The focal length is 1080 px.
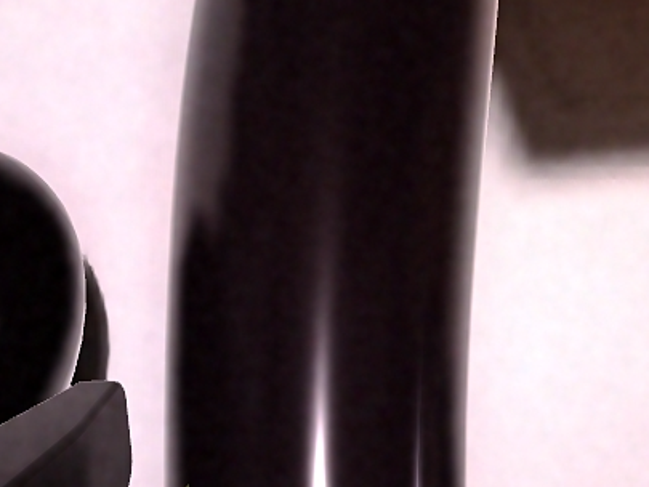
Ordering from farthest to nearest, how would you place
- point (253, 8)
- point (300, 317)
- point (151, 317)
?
1. point (151, 317)
2. point (253, 8)
3. point (300, 317)

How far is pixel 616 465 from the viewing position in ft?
0.808

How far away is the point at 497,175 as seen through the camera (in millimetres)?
255

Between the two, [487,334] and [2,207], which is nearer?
[2,207]

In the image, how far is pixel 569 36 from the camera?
0.880ft

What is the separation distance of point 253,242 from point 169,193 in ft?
0.217

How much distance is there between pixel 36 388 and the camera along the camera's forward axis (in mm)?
178

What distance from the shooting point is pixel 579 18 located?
0.270 meters

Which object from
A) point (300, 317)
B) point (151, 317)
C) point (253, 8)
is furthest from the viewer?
point (151, 317)

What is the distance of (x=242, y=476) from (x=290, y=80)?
0.066 m

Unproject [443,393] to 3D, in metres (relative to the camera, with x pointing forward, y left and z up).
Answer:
(0.175, -0.019, -0.024)

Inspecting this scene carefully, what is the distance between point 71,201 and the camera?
23.2 centimetres

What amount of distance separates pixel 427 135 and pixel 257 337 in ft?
0.151

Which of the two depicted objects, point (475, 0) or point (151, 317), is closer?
point (475, 0)

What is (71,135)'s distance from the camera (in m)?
0.235

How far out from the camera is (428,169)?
183 millimetres

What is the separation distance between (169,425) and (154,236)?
0.063 meters

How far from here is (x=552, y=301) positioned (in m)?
0.251

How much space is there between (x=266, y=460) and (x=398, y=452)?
2.0 cm

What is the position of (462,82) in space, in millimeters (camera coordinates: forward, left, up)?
(194, -25, 29)

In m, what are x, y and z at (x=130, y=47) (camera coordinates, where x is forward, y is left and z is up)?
(0.242, 0.043, 0.044)

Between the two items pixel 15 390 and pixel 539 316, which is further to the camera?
pixel 539 316

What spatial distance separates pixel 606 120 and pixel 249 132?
11.8cm
